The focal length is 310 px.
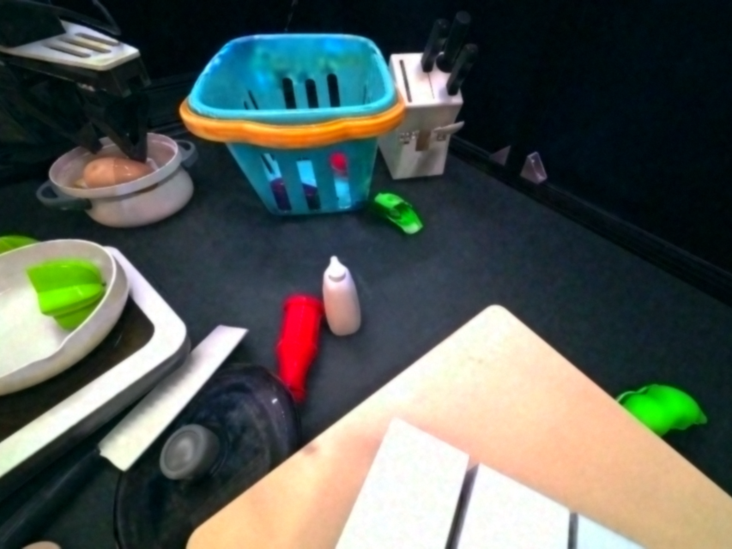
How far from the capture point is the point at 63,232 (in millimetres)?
364

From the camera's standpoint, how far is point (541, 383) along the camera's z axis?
0.121m

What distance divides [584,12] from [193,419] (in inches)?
18.04

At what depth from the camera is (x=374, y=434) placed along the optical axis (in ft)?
0.372

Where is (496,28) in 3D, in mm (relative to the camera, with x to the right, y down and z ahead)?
(153, -283, 342)

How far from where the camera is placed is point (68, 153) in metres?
0.362

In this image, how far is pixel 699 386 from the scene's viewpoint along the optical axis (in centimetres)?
21.7

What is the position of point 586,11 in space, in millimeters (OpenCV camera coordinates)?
(208, -246, 270)

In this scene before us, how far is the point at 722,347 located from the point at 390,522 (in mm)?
346

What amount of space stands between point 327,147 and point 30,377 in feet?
0.824

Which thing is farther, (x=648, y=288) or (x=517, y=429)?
(x=648, y=288)

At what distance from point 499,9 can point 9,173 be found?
0.610 meters

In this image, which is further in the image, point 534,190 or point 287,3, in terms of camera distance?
point 287,3

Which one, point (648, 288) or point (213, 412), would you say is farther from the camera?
point (648, 288)

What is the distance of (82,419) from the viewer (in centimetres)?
20.1

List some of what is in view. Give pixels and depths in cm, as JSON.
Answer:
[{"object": "toy cleaver", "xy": [173, 399], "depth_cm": 21.7}]

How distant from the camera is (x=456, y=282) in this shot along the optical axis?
295 millimetres

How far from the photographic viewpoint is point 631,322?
256 millimetres
